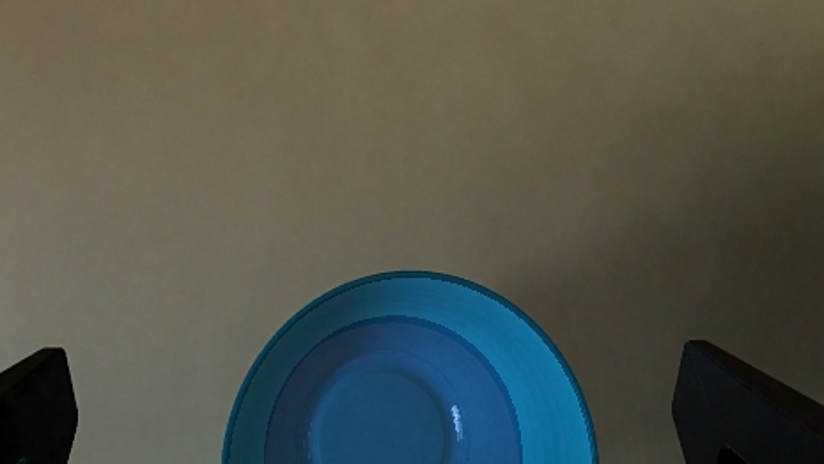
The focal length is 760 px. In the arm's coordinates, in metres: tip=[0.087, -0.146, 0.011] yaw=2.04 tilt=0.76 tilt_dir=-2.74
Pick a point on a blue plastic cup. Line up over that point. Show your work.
Blue plastic cup: at (445, 417)
Where the gripper would land: (353, 382)
Offset right in the image ≈ 0.024 m
Offset up in the image ≈ -0.009 m
Image right, in the arm's axes = (cos(yaw), sin(yaw)) = (cos(2.04), sin(2.04)) = (-0.452, 0.892)
Image up, in the arm's axes = (-sin(yaw), cos(yaw)) = (-0.892, -0.452)
Move = offset right · image right + offset up · image up = 0.024 · (-0.452, 0.892) + (-0.009) · (-0.892, -0.452) = (-0.003, 0.025) m
New position = tip + move = (0.087, -0.146) + (-0.003, 0.025) = (0.084, -0.121) m
Distance to move = √((-0.003)² + 0.025²) = 0.025 m
Lined up before the move (within 0.02 m)? 0.025 ≥ 0.02, so no
